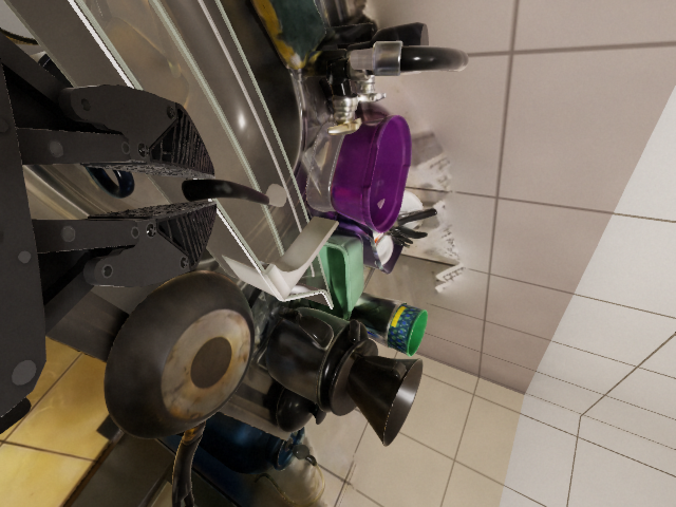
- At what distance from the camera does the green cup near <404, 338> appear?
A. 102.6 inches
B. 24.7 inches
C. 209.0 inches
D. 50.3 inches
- B.
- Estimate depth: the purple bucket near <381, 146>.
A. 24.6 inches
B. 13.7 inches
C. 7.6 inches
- A.
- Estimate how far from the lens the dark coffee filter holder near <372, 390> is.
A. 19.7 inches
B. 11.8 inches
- A.
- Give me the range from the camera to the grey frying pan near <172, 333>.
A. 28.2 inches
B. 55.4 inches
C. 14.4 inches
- C.
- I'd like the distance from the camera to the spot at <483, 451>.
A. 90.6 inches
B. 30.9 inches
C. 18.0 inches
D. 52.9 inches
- D.
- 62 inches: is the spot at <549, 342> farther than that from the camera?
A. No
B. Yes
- A.
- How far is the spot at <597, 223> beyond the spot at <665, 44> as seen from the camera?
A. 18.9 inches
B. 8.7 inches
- B.
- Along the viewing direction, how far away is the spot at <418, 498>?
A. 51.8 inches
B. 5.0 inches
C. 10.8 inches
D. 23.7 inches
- A.
